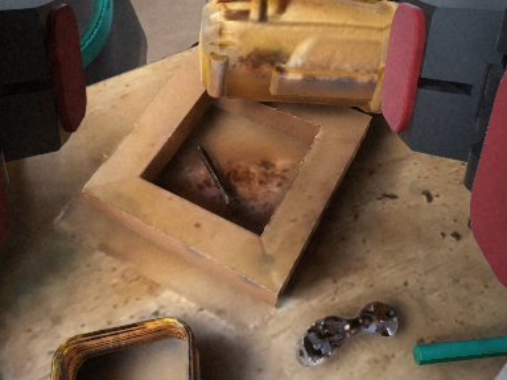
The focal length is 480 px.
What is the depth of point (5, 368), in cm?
18.9
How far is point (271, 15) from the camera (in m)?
0.211
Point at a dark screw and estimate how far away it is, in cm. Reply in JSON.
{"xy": [230, 206], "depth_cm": 22.4}
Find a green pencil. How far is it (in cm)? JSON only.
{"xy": [497, 346], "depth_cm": 18.5}
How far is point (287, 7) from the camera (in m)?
0.212
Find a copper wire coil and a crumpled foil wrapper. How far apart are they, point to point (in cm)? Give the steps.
Copper wire coil: pixel (70, 355), depth ≈ 17.6 cm
Crumpled foil wrapper: pixel (326, 335), depth ≈ 18.9 cm
Offset in the image plane ≈ 9.6 cm
Depth offset = 18.9 - 17.6 = 1.3 cm
Straight-line distance = √(offset in the image plane² + depth offset²) = √(9.6² + 1.3²) = 9.7 cm
